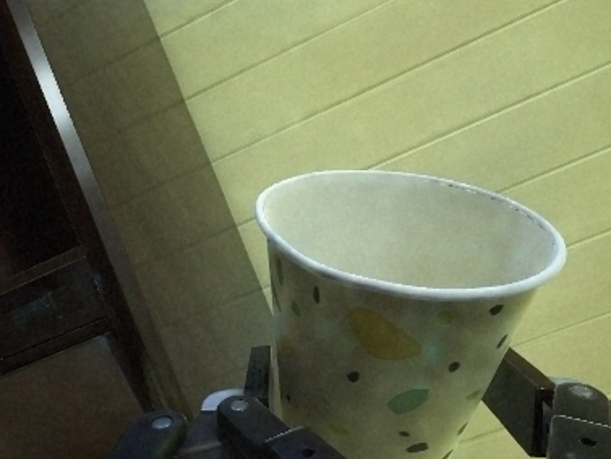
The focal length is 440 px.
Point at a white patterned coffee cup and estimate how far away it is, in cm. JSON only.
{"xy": [371, 304], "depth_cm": 10.0}
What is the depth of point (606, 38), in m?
0.470
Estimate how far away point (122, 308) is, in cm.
24.9
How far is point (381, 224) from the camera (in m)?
0.177
